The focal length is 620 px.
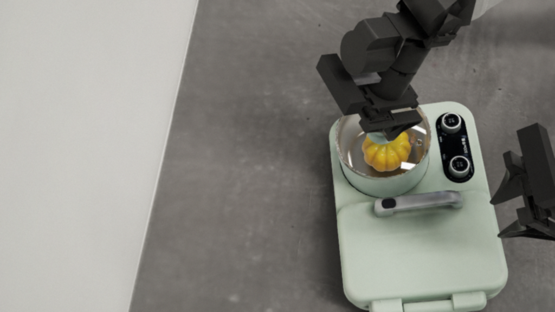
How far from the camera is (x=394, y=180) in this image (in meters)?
1.00

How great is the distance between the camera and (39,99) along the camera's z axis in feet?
2.79

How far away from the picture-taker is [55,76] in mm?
886

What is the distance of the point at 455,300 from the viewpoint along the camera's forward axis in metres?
0.96

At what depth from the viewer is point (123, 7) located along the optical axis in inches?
42.32

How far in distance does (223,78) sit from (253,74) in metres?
0.07

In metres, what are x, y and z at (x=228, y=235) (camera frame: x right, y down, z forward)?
(-0.092, 0.149, 1.159)

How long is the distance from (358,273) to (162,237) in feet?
1.31

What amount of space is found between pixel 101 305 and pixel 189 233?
213 mm

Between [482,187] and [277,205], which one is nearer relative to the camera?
[482,187]

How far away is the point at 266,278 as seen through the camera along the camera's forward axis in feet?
3.65

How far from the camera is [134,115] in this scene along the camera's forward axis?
1134 mm

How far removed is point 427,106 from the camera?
1.13 metres

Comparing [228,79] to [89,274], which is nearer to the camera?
[89,274]

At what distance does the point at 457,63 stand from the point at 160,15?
0.59 meters

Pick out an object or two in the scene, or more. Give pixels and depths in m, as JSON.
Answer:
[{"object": "small green pot", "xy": [398, 182], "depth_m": 1.017}]

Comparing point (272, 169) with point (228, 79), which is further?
point (228, 79)

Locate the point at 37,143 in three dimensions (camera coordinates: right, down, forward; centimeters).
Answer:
(-32.9, -1.7, 85.1)
